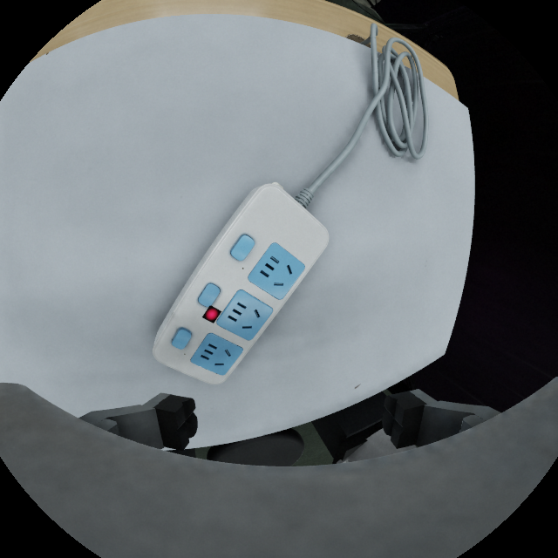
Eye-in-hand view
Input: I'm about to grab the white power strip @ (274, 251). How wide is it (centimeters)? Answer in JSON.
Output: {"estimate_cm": 7}
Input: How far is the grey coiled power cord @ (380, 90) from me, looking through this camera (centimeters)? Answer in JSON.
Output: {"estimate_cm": 16}
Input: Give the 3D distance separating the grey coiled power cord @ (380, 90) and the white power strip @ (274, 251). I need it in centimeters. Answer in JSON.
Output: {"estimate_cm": 20}
